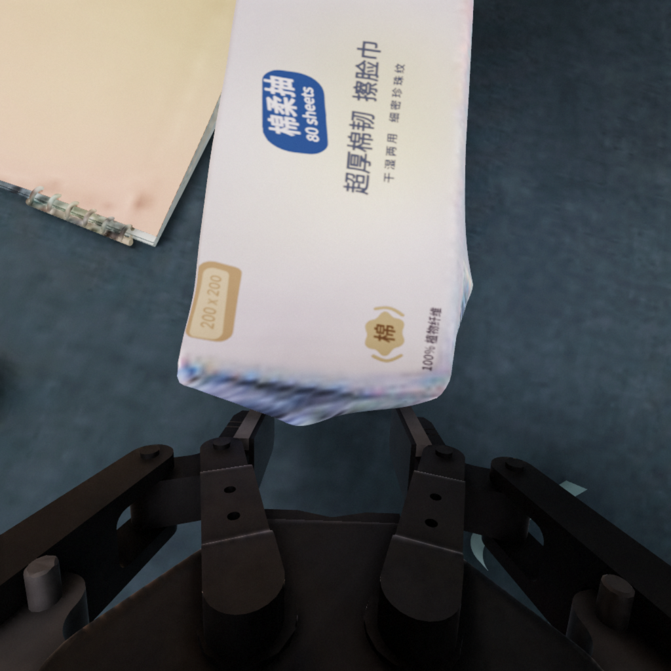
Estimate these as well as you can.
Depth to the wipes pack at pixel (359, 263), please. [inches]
5.2 inches

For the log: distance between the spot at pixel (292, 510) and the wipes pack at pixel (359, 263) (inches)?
3.2 inches

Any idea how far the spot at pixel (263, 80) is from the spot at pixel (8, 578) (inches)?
6.3 inches

